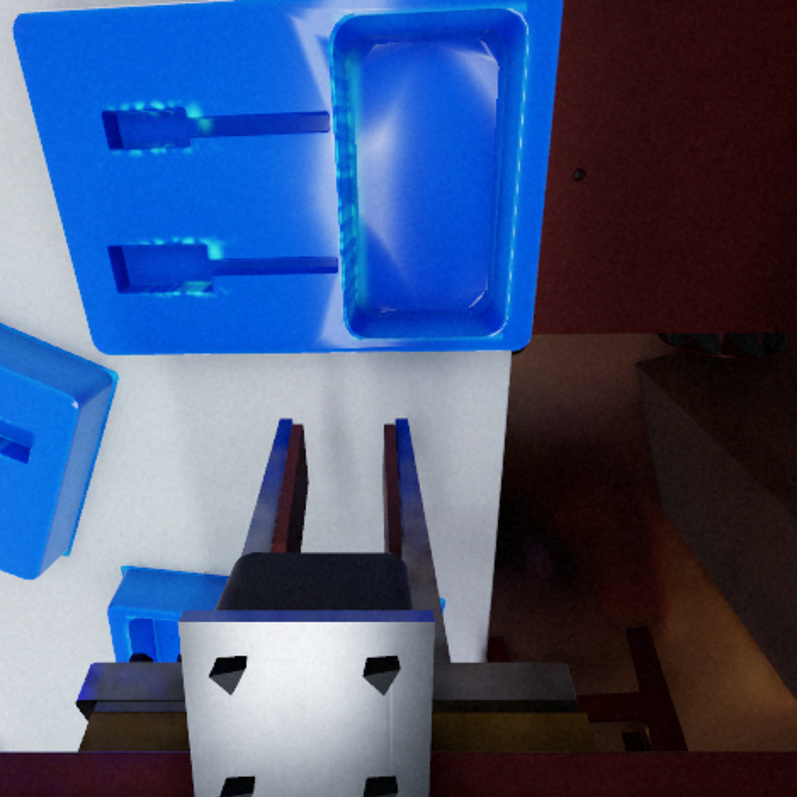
Prompt: Am I closer to the surface at <53, 62> or to the surface at <294, 325>?
Response: the surface at <294, 325>

Prompt: How far left or right of the fingertips is the blue plastic tray at <4, 488>?
Response: left by 0.131 meters

Prompt: tcp to the blue plastic tray at <4, 488> along the approach axis, how far
Response: 0.029 meters

Prompt: side-to-side offset of the surface at <529, 237> from fingertips
Response: right by 0.053 meters

